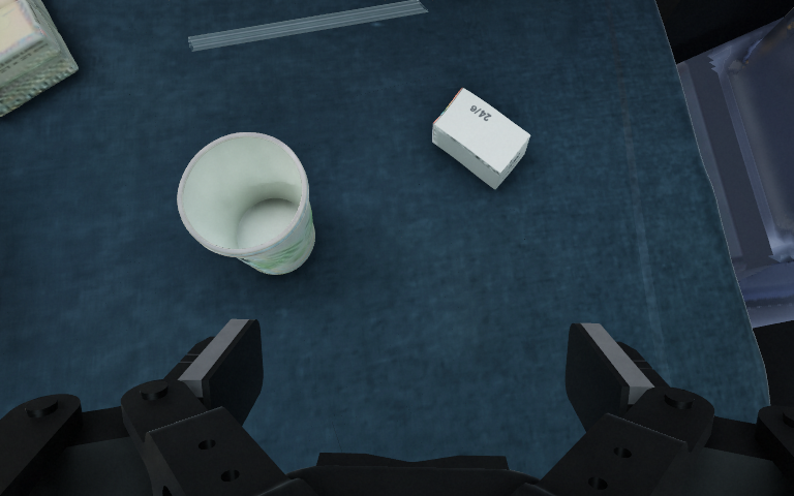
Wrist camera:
In the real world, how wide is the small white box @ (461, 124) in mm? Format: JSON -> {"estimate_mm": 44}
Before the grasp: does the white paper cup @ (256, 184) fit within a 200 mm grip aperture? Format: JSON -> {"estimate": true}
What's the camera's distance to the white paper cup @ (256, 184) in mm? Format: JSON -> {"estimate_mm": 350}
What distance is the paper cup @ (289, 250) from the camera at in mm? Format: JSON -> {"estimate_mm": 317}
Taking depth into account, what's the distance between the clear straw @ (209, 40) and the white paper cup @ (256, 184) in mm? Format: JSON -> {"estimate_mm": 137}
Estimate the physical length of the small white box @ (461, 124) from the picture. [mm] Format: JSON -> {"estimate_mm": 62}
